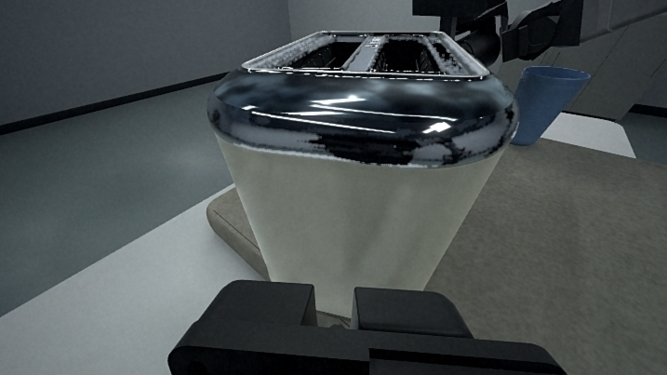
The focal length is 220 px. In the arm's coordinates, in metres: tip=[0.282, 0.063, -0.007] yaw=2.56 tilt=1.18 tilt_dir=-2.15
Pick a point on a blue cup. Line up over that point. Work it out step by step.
Blue cup: pixel (537, 104)
Spot straight below the gripper: (336, 364)
Offset right in the picture ≈ 0.292 m
Offset up in the picture ≈ 0.332 m
Picture right, in the arm's axes = (cos(yaw), sin(yaw)) = (cos(2.56), sin(2.56)) = (-0.836, 0.549)
Picture up, in the arm's axes = (-sin(yaw), cos(yaw)) = (-0.549, -0.836)
Move = offset right × picture right + offset up × picture up = 0.292 × (-0.836, 0.549) + 0.332 × (-0.549, -0.836) = (-0.426, -0.117) m
New position = tip + move = (0.282, 0.063) + (-0.426, -0.117) = (-0.144, -0.054) m
Distance to move = √((-0.426)² + (-0.117)²) = 0.442 m
Lined up already (within 0.02 m)? 0.442 ≥ 0.02, so no
